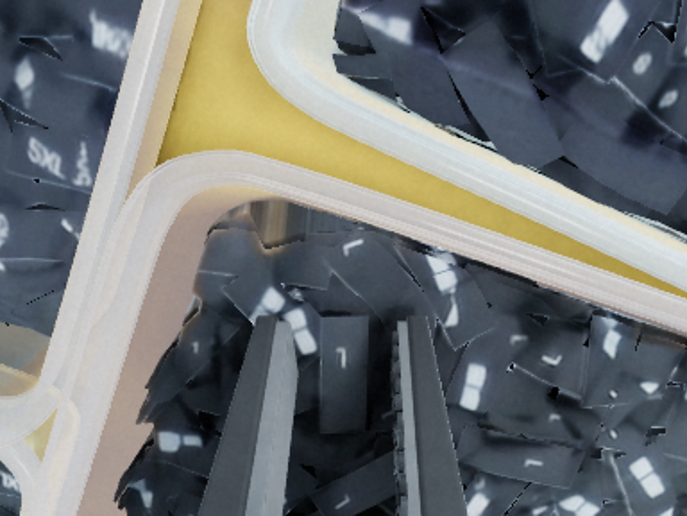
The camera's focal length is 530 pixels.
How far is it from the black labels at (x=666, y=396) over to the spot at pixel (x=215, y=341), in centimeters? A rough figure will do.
11 centimeters
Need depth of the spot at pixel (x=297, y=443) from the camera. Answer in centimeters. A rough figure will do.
14 centimeters
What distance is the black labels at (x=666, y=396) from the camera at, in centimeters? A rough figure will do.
13 centimeters
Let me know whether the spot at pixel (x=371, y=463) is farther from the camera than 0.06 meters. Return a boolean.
true
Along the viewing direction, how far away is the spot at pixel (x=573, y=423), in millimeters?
132 millimeters
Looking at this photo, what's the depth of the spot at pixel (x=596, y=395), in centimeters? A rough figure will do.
13 centimeters
